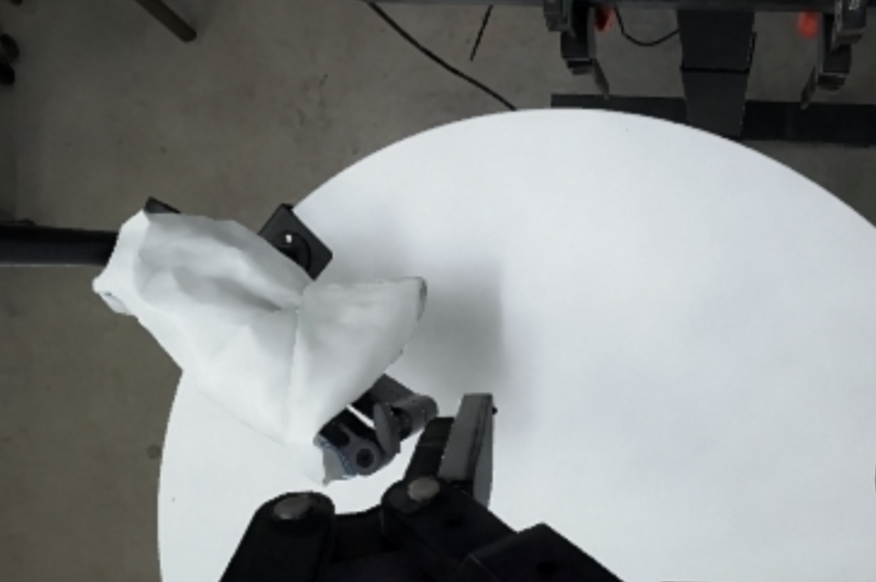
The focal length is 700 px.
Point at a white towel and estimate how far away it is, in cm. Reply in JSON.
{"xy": [231, 311], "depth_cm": 50.2}
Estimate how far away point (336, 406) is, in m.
0.474
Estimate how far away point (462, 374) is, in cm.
72.3
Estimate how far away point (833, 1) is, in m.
0.499
